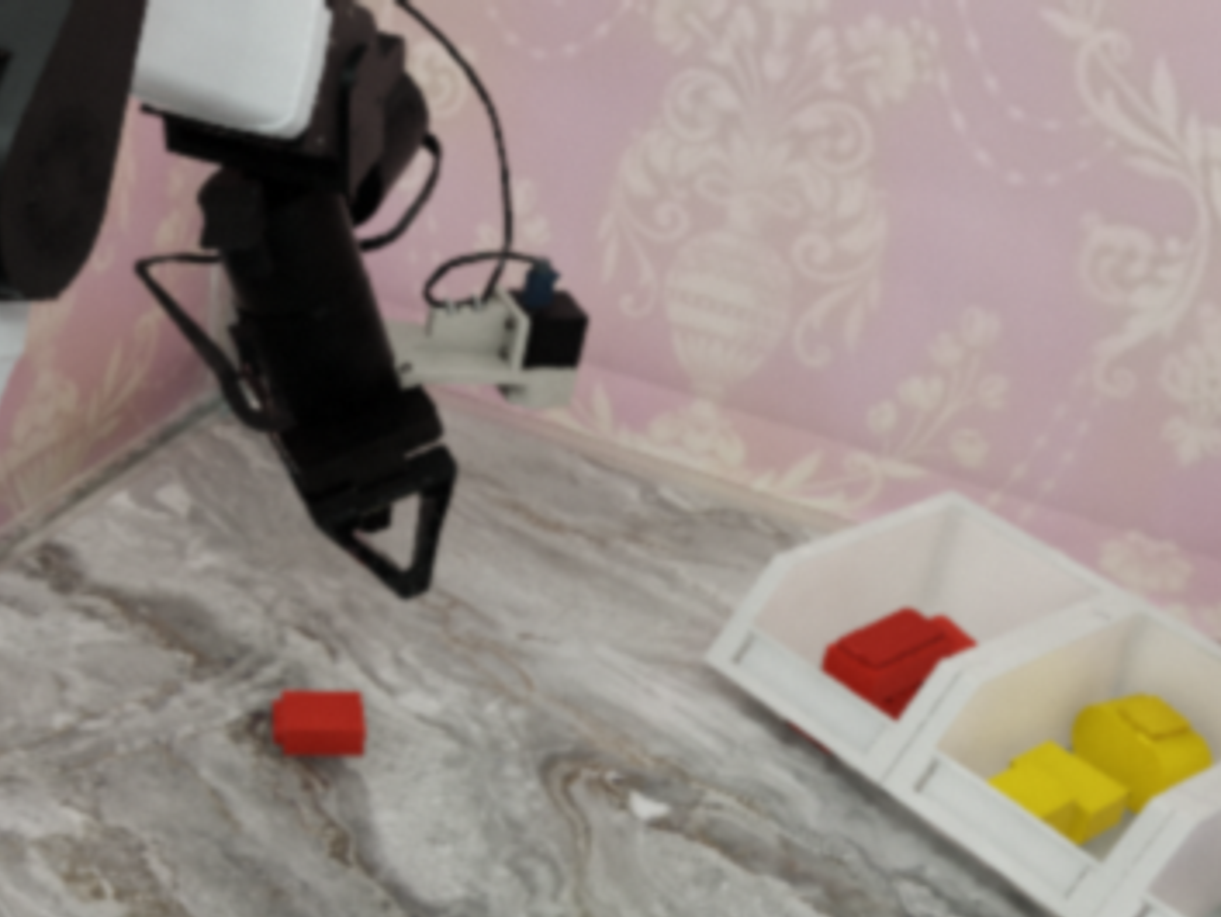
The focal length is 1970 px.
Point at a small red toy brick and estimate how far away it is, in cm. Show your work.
Pixel: (330, 724)
Opposite edges: (273, 720), (366, 725)
Size in the image = √((366 − 273)² + (725 − 720)²) = 93 px
True size ≈ 4.4 cm
Depth = focal length × true size / size in the image = 1970 × 4.4 / 93 = 93.2 cm
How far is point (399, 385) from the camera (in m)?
0.851
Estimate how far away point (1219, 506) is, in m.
1.110
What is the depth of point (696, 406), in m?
1.231
